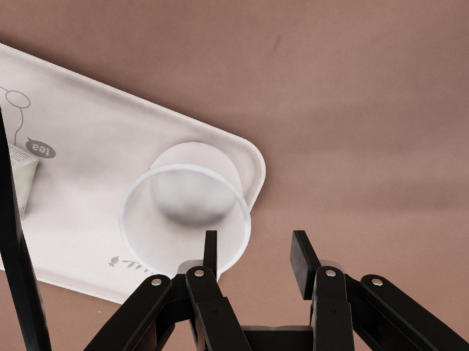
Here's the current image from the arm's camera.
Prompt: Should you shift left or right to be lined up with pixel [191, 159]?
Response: left

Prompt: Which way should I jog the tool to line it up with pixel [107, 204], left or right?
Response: left

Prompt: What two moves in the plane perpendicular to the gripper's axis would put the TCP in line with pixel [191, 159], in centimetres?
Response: left by 4.1 cm, up by 3.5 cm

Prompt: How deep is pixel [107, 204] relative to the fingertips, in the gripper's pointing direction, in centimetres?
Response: 12.3 cm

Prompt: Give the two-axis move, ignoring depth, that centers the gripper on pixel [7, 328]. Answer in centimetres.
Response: left by 28.4 cm, down by 20.0 cm

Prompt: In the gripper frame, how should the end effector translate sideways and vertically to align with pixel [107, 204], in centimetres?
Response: left by 13.4 cm, down by 3.1 cm

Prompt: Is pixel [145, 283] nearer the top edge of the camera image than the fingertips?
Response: no

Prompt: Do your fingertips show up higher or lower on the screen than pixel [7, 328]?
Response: higher

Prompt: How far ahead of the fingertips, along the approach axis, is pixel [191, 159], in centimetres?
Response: 5.8 cm

